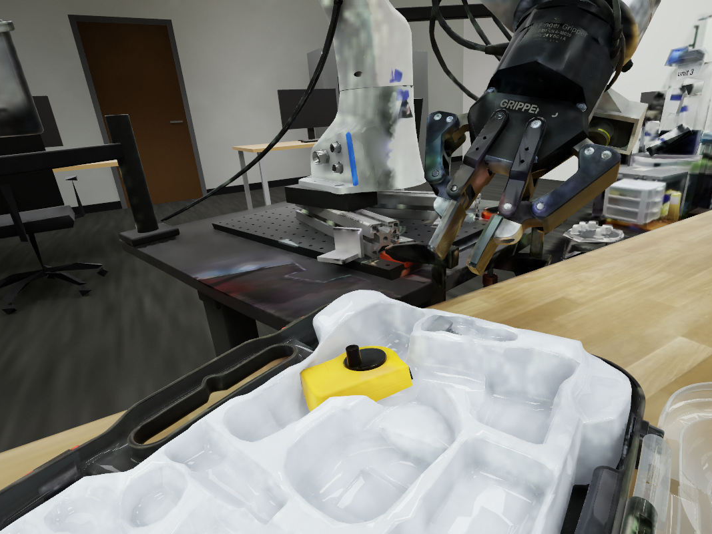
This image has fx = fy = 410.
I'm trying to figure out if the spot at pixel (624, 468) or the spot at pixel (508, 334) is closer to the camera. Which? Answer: spot at pixel (624, 468)
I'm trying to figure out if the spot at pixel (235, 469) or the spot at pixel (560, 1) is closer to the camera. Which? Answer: spot at pixel (235, 469)
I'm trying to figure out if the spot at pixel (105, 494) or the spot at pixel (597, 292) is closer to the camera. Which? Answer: spot at pixel (105, 494)
